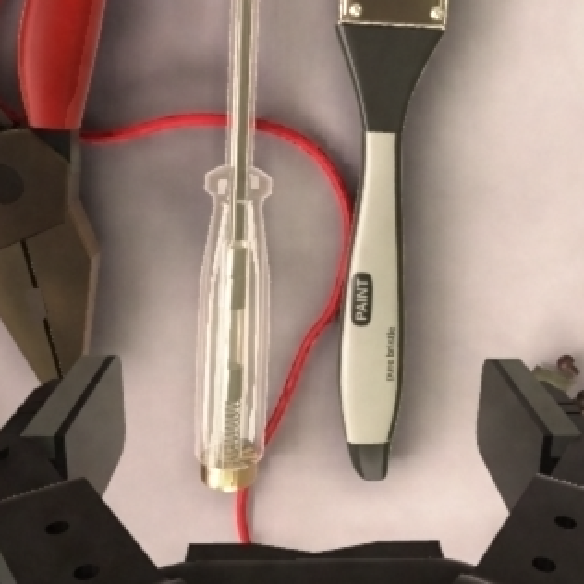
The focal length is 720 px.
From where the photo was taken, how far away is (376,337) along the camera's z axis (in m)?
0.195

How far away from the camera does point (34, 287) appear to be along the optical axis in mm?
193

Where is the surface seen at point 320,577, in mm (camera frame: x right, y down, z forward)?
(4, 32, 81)

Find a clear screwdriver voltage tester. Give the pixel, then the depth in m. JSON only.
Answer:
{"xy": [222, 337], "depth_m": 0.186}

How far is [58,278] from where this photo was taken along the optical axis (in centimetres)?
19.2

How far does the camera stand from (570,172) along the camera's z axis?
0.193 meters

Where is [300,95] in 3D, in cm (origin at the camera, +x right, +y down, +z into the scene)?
(0.3, -5.1, 18.9)

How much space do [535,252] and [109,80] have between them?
123 mm

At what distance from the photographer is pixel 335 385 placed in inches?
8.36

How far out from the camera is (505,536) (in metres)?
0.078

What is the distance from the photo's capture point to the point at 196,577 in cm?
8.1

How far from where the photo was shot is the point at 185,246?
201 millimetres
